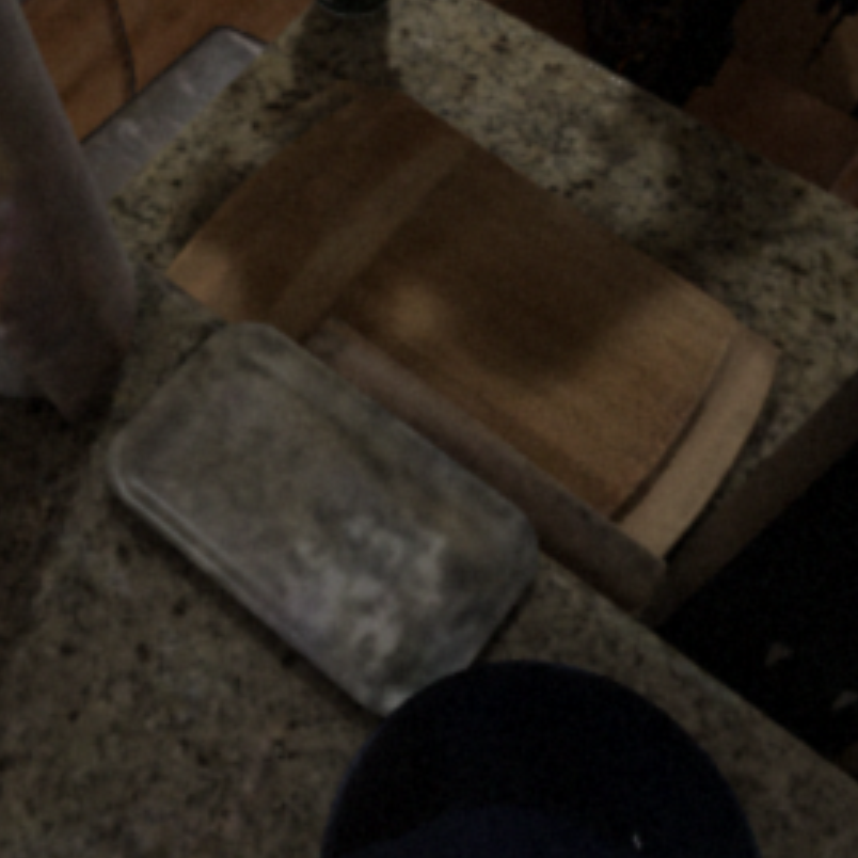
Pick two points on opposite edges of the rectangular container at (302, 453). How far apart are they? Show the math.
Actual span: about 25.3 cm
Edge pixels: (169, 378), (483, 643)
Span in the image = sqrt((483 - 169)^2 + (643 - 378)^2) = 411 px
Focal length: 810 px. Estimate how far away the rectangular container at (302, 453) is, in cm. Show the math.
Depth = focal length * actual span / span in the image = 810 * 25.3 / 411 = 49.9 cm
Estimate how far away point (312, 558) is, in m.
0.49
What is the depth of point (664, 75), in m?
1.30
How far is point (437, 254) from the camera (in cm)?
66.1
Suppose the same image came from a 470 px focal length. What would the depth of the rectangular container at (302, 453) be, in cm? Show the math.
Depth = focal length * actual span / span in the image = 470 * 25.3 / 411 = 28.9 cm
